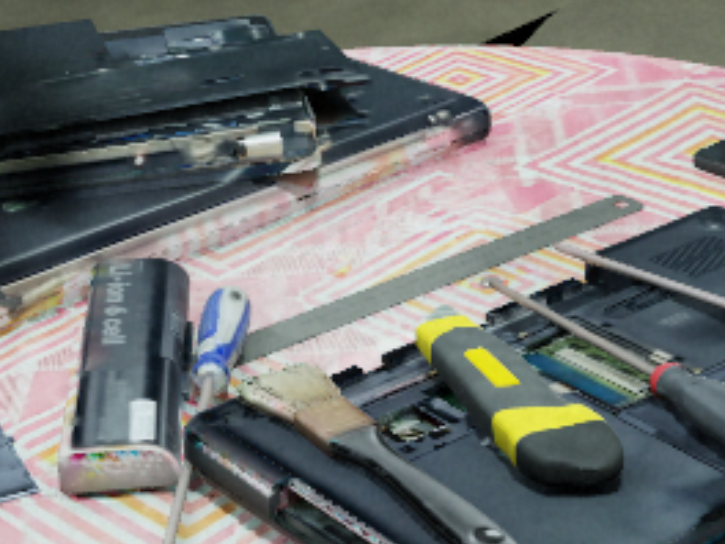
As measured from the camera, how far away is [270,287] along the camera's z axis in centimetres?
108.6

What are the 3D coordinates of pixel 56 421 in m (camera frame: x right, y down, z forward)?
(-0.144, 0.070, 0.968)

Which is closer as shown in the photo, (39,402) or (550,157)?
(39,402)

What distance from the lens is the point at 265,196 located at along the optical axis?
1150 mm

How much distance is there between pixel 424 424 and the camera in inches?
34.95

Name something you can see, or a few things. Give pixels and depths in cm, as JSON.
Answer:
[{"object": "dark grey disassembled laptop", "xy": [223, 111], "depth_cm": 120.1}, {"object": "black laptop battery", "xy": [133, 306], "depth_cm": 102.4}, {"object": "paint brush", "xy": [361, 438], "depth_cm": 84.9}]

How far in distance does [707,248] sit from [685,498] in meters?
0.235

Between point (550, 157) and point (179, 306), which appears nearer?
point (179, 306)

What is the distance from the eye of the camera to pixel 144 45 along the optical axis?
1328mm

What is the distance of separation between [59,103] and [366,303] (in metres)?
0.250

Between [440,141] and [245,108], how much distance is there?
4.64 inches

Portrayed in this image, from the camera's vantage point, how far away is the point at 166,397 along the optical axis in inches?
37.13

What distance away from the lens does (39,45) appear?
4.246ft

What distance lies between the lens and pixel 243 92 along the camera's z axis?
1182 mm

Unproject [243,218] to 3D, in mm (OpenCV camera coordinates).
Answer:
(-66, -30, 1144)

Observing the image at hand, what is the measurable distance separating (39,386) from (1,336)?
0.063 meters

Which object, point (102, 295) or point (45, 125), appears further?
point (45, 125)

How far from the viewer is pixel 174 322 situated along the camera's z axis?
1.015 meters
